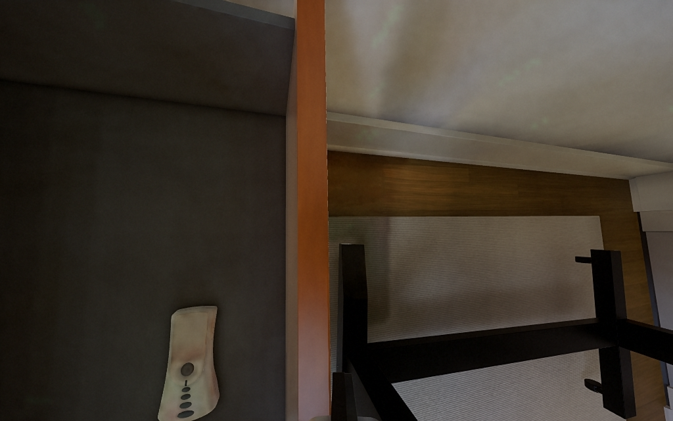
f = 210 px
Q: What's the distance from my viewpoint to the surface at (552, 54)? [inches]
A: 14.3 in.
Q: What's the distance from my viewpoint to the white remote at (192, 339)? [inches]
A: 10.2 in.
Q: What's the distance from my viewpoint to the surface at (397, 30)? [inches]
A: 12.5 in.
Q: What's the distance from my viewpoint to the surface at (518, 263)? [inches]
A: 35.2 in.
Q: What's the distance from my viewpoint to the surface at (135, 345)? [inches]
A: 10.6 in.
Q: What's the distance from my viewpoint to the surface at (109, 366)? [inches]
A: 10.3 in.
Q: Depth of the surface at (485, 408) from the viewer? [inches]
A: 30.8 in.
